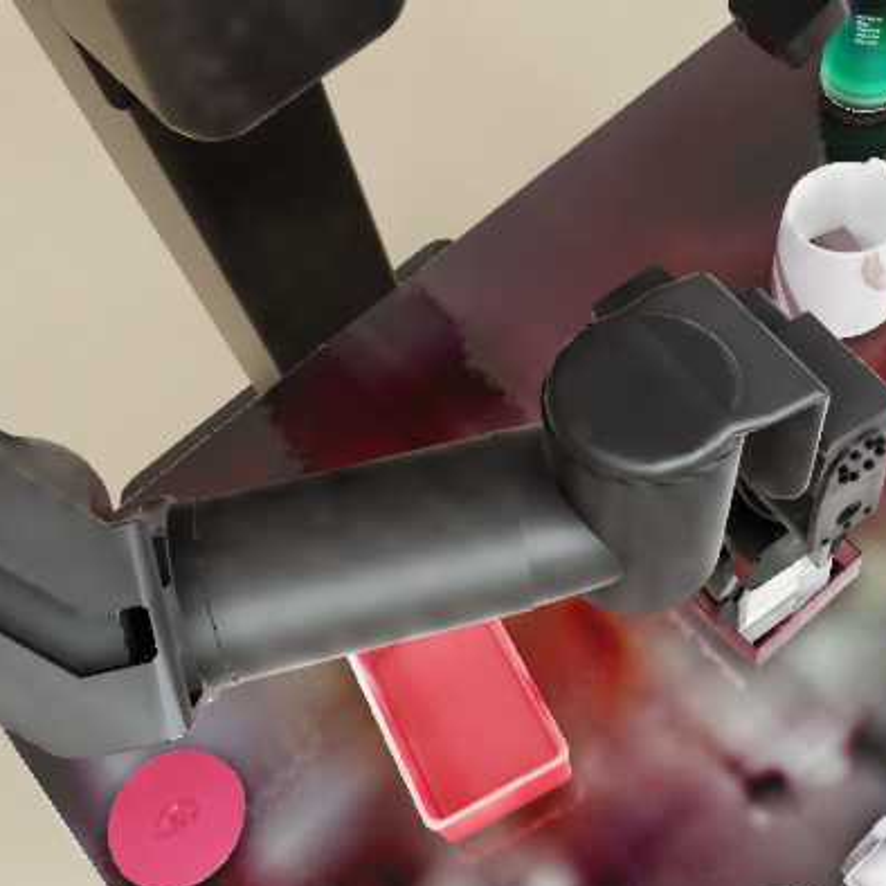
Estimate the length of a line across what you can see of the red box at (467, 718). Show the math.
Real span ≈ 9.4 cm
Edges: (393, 753), (534, 687)
Apparent span = √((534 - 393)² + (753 - 687)²) = 156 px
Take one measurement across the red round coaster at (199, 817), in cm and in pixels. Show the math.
Real span ≈ 9.0 cm
Edges: (110, 820), (244, 820)
Apparent span = 244 - 110 = 134 px
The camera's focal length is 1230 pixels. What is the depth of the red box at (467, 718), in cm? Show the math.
Depth = focal length · real span / apparent span = 1230 · 9.4 / 156 = 74.1 cm
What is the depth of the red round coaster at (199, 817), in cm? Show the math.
Depth = focal length · real span / apparent span = 1230 · 9.0 / 134 = 82.6 cm
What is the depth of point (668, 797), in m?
0.77
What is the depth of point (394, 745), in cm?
74.6
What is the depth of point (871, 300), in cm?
87.2
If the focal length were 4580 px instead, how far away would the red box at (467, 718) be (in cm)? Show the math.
Depth = focal length · real span / apparent span = 4580 · 9.4 / 156 = 276.0 cm
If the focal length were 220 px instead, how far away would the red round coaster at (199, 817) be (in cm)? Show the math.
Depth = focal length · real span / apparent span = 220 · 9.0 / 134 = 14.8 cm
